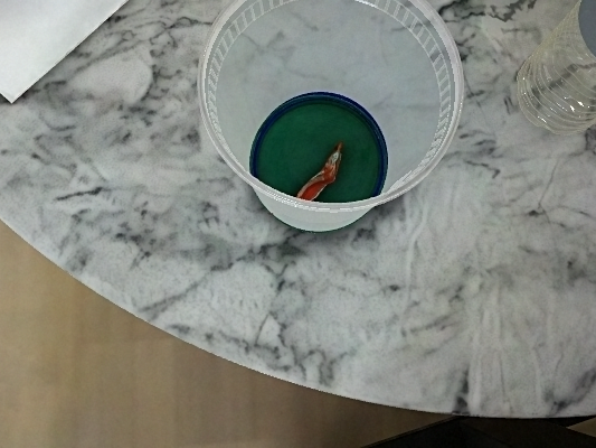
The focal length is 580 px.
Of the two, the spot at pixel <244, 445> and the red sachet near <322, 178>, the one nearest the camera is the red sachet near <322, 178>.
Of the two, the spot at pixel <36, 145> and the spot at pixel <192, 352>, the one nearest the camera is the spot at pixel <36, 145>.
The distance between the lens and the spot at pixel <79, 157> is 15 inches.
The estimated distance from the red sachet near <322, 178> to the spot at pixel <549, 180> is 6 inches.
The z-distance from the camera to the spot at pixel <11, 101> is 15 inches.
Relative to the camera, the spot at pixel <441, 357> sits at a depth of 14 inches.
